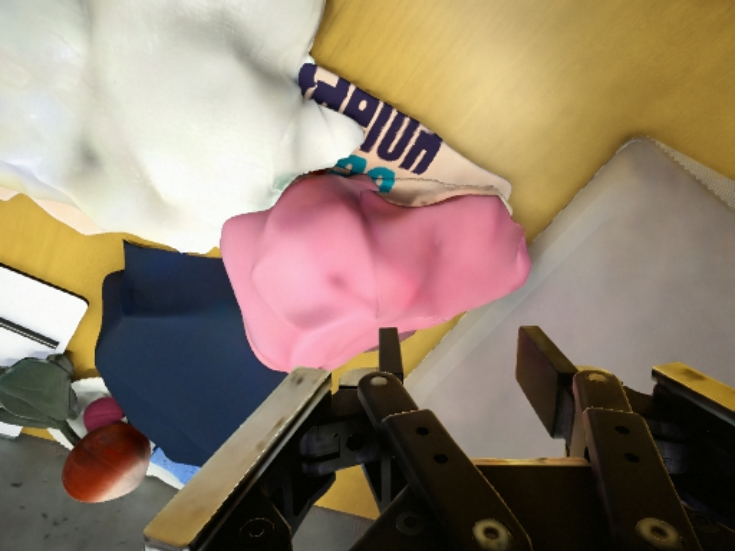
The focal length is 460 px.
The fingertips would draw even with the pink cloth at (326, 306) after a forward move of 14.7 cm.
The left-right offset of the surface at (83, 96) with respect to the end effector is 19.9 cm left.
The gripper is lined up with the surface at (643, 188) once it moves 15.1 cm right and 4.5 cm up.
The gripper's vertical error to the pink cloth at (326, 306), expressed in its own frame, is 3.7 cm down.
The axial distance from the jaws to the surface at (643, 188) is 15.5 cm.
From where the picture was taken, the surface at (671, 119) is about 33.1 cm away.
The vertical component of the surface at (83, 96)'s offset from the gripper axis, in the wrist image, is 10.0 cm up.
